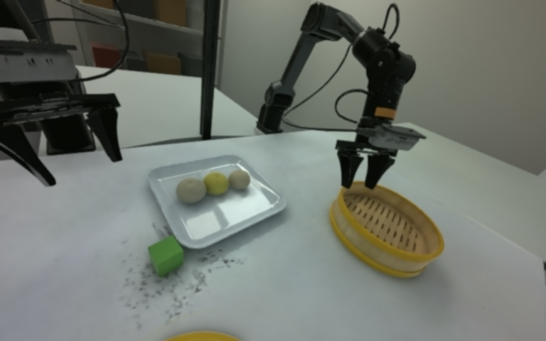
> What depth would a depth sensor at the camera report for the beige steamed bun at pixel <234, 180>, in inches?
Around 16.8 inches.
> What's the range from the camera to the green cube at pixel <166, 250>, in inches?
Around 10.6 inches.
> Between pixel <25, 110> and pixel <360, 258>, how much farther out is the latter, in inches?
Around 6.3 inches.
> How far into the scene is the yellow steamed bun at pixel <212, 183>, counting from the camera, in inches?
Around 15.7 inches.
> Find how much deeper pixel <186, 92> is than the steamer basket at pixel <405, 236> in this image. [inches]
Around 24.1 inches.
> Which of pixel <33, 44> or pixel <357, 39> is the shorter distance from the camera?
Pixel <33, 44>.
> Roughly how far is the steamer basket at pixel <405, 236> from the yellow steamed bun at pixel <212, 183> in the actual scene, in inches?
Around 16.6 inches.
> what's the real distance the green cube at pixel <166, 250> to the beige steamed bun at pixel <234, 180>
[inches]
Around 7.5 inches.
